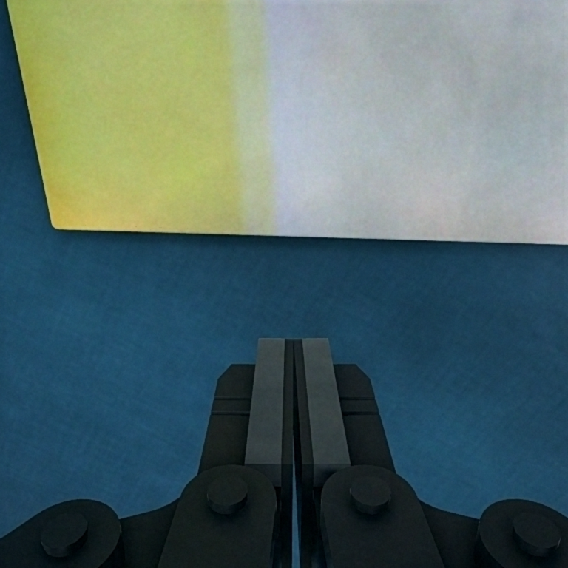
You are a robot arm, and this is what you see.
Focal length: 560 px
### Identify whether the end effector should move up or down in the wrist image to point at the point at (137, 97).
up

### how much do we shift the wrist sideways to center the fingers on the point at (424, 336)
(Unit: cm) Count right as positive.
3.5

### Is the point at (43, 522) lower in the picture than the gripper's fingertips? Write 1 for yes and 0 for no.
1

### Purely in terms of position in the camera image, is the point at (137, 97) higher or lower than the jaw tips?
higher

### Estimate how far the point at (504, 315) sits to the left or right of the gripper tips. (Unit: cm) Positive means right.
5.4

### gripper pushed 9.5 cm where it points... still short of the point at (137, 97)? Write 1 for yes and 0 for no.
0

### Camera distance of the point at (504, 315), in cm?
14.2

